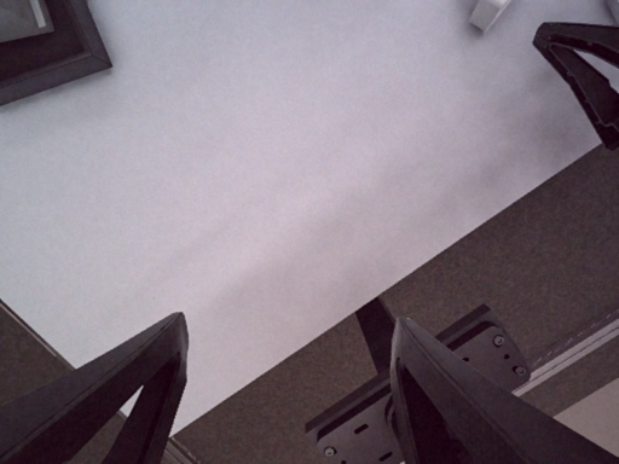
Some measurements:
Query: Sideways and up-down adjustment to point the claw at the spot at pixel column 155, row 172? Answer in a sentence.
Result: Translate 119 mm to the left and 7 mm up.
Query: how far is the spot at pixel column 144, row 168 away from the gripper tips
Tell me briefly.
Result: Approximately 215 mm.
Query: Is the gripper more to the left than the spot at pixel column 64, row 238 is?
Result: nope
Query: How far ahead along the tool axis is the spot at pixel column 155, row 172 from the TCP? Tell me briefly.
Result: Still 172 mm.
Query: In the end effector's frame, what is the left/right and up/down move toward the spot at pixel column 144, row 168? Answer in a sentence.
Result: To center the spot at pixel column 144, row 168 on the tool axis, the gripper moves 128 mm to the left and 10 mm up.
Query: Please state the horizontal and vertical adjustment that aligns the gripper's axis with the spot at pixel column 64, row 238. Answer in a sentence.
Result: The in-plane displacement from the gripper axis to the spot at pixel column 64, row 238 amounts to 203 mm to the left and 47 mm down.
